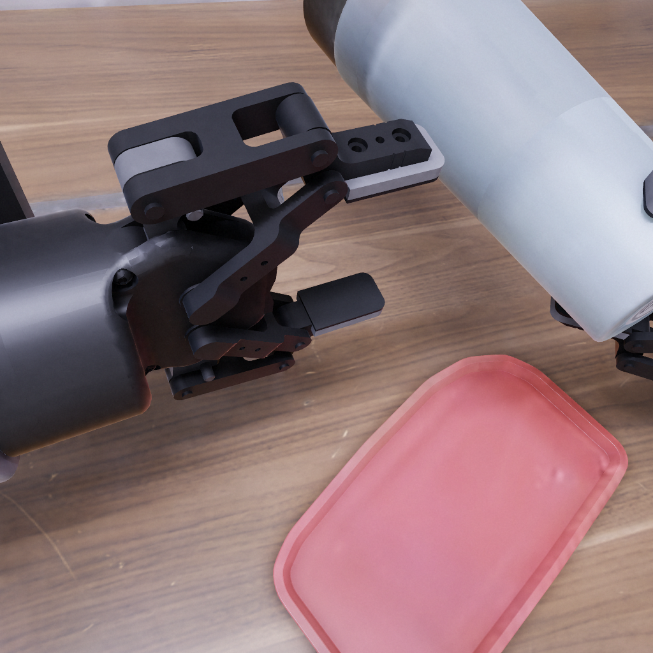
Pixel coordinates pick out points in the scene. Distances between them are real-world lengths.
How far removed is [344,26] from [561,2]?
1.945ft

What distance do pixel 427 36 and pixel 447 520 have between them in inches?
11.68

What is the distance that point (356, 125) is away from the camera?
57.8 cm

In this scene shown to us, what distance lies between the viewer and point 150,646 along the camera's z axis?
33.9 centimetres

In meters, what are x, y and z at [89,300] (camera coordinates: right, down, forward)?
(-0.069, -0.008, 0.169)

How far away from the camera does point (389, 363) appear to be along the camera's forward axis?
45.2cm

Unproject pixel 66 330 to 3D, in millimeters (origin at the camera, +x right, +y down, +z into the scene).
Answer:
(-75, 1, 167)

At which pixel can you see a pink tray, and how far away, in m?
(507, 451), 0.426 m

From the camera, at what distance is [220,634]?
347 millimetres

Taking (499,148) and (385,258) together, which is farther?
(385,258)

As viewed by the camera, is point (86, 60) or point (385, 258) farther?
point (86, 60)

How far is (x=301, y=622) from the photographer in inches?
13.66

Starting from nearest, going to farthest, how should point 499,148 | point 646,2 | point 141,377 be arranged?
1. point 141,377
2. point 499,148
3. point 646,2

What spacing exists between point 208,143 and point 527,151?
5.74 inches

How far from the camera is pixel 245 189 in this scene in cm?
16.2

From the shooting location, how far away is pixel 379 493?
1.307ft

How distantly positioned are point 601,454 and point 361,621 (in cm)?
21.7

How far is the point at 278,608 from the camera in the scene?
0.36m
